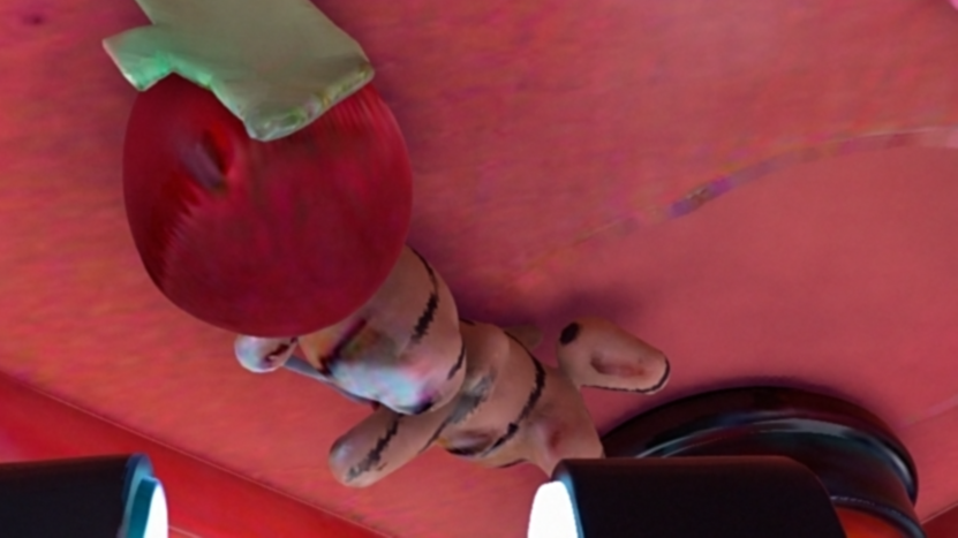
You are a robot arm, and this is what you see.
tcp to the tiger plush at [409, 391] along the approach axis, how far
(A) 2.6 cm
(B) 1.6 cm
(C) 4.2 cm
C
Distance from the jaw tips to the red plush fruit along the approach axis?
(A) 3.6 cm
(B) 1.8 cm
A
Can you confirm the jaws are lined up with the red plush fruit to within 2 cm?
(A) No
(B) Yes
A
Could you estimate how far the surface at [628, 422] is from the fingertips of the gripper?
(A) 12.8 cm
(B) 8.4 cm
A
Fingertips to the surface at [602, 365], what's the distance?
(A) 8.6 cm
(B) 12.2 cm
A
